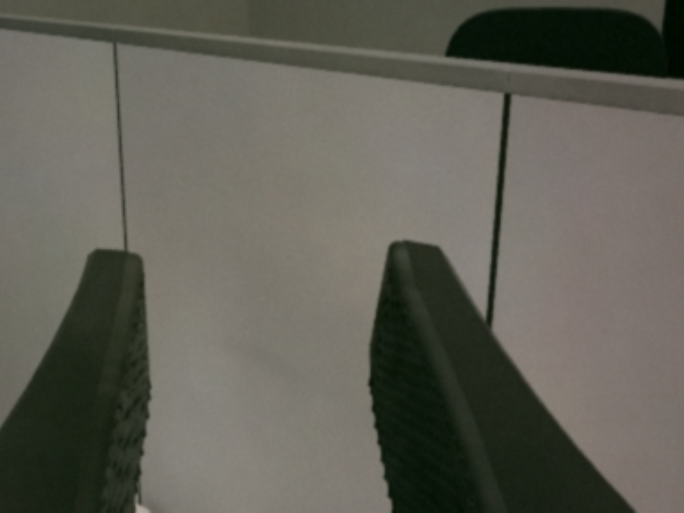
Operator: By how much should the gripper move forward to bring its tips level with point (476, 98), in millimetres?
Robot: 321 millimetres
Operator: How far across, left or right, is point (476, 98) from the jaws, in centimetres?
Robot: right: 12.3 centimetres
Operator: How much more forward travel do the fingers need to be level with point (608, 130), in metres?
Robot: 0.264 metres
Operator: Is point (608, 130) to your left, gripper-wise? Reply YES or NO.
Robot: NO
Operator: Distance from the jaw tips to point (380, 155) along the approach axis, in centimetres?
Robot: 35.2 centimetres
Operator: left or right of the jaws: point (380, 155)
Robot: right
